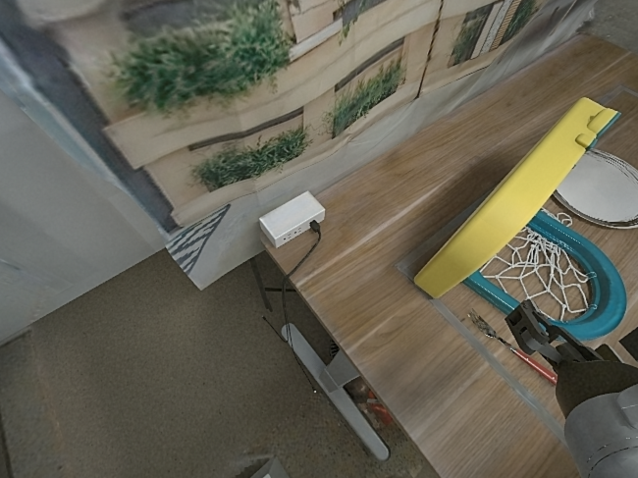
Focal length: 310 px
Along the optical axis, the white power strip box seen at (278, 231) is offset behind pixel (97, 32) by 14.6 in.
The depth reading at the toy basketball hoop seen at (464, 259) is 19.9 in.
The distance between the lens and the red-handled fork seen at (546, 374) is 23.6 in.
